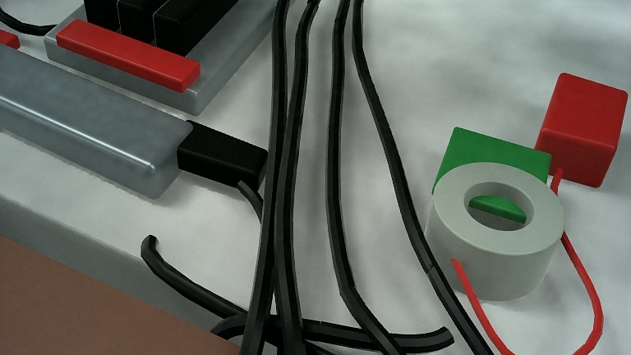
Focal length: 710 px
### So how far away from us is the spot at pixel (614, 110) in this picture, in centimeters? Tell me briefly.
The depth of the spot at pixel (614, 110) is 26.0 centimeters.

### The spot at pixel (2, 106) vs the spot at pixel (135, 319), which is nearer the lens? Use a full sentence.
From the camera's viewpoint, the closer of the spot at pixel (2, 106) and the spot at pixel (135, 319) is the spot at pixel (135, 319).

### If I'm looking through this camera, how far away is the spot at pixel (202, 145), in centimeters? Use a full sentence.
From the lens, the spot at pixel (202, 145) is about 24.3 centimeters away.

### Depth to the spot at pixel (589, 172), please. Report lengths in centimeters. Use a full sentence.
Seen from the camera, the spot at pixel (589, 172) lies at a depth of 25.4 centimeters.

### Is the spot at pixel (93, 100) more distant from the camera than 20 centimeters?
Yes.

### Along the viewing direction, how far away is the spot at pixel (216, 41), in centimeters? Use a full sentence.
The picture puts the spot at pixel (216, 41) at a depth of 29.4 centimeters.

